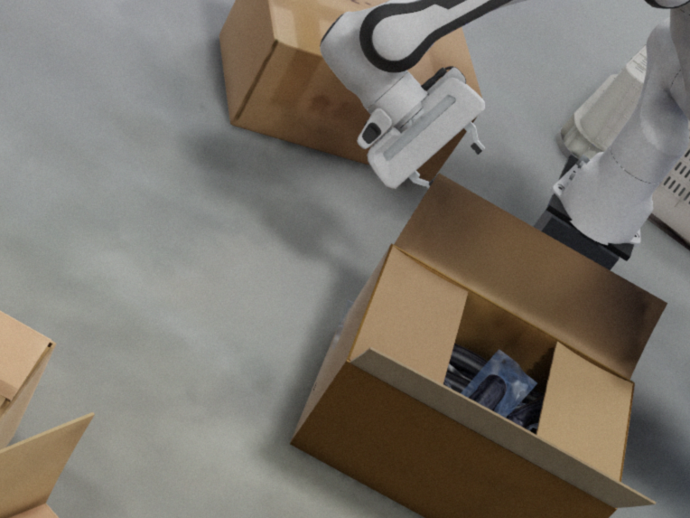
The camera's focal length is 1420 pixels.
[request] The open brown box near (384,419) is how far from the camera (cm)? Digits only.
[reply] 201
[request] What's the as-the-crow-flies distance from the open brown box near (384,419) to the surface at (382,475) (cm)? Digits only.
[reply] 11
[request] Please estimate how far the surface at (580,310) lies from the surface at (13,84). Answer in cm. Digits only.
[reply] 101
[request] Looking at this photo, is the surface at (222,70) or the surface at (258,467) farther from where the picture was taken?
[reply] surface at (222,70)
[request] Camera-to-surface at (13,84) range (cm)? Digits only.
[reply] 238
